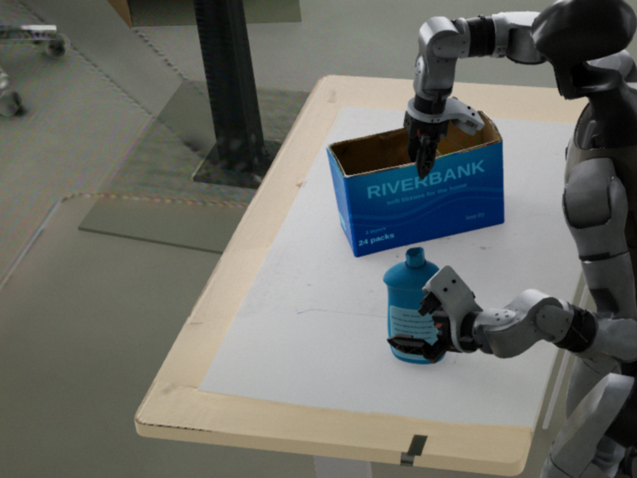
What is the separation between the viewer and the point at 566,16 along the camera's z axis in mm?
3008

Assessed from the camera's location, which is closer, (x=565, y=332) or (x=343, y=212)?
(x=565, y=332)

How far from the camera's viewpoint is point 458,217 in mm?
3548

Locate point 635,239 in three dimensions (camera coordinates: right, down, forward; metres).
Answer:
(0.443, 0.001, 3.127)

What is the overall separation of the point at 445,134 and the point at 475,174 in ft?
0.365

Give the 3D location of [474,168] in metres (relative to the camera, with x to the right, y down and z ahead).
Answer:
(0.243, -0.110, 3.498)

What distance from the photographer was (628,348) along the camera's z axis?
302.9 centimetres

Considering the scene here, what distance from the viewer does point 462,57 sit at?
3371 millimetres

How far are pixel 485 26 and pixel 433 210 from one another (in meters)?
0.337

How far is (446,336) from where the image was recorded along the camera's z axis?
3007 mm

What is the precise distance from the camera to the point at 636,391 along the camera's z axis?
10.656 feet

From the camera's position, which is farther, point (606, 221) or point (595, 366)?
point (595, 366)

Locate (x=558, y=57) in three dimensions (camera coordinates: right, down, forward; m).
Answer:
(0.324, -0.245, 3.022)

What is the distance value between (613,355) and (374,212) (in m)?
0.608

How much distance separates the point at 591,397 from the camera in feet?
10.773

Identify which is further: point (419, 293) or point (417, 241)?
point (417, 241)

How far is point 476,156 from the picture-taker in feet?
11.433

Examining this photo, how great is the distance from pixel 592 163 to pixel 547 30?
0.631ft

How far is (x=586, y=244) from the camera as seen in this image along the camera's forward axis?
119.05 inches

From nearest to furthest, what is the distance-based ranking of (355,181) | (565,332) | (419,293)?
(565,332) → (419,293) → (355,181)

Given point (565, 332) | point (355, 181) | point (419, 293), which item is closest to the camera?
point (565, 332)

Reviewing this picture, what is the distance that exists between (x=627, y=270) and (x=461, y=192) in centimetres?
53.6

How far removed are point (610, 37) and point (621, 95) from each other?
11.6 centimetres
